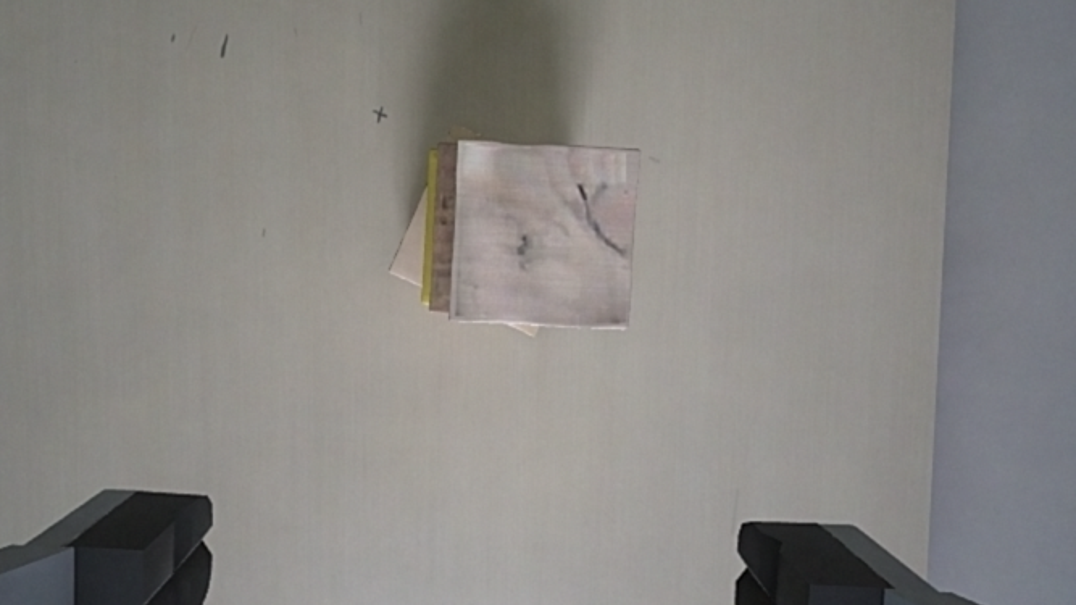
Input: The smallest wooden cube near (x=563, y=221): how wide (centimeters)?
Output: Roughly 3.9 cm.
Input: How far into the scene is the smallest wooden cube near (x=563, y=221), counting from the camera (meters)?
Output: Roughly 0.122 m.
